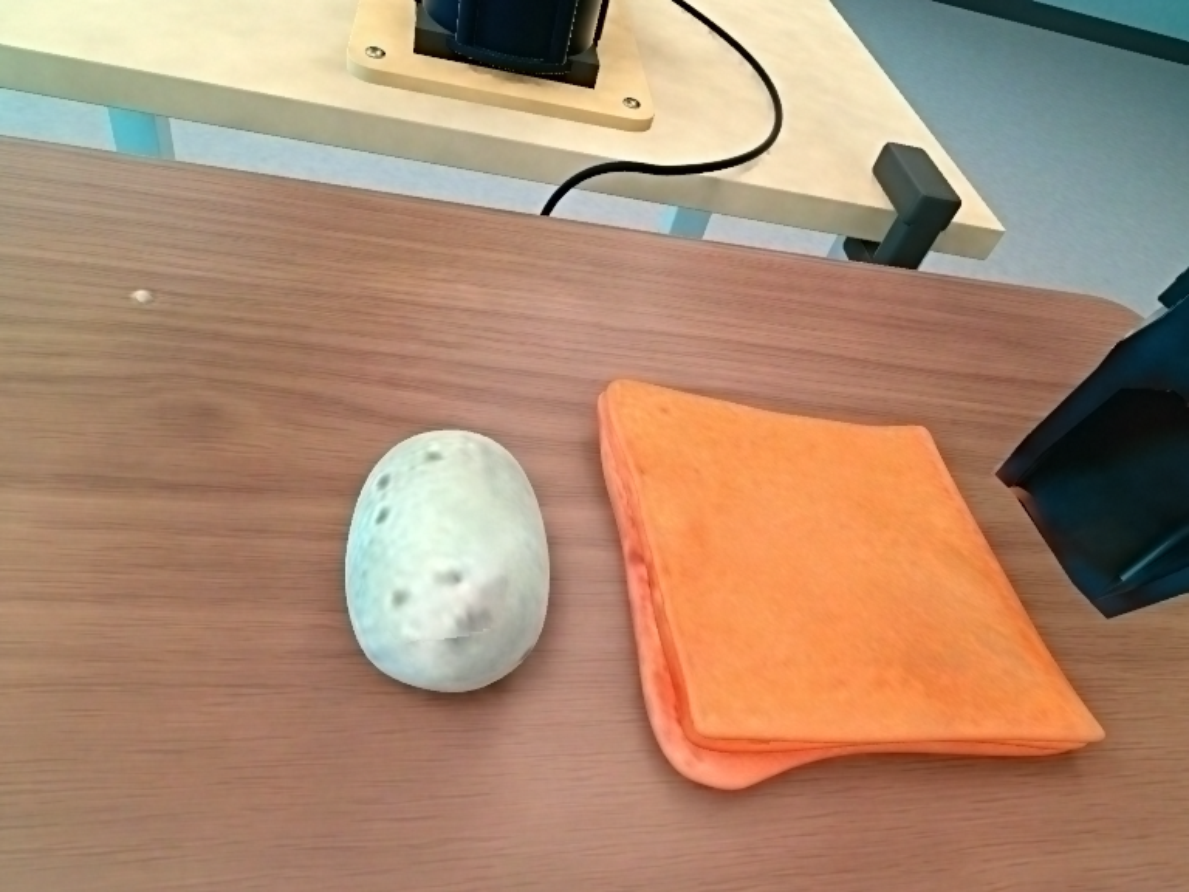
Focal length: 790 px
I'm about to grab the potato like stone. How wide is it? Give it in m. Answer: 0.040 m
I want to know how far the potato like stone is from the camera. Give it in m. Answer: 0.144 m
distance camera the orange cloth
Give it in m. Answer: 0.193 m
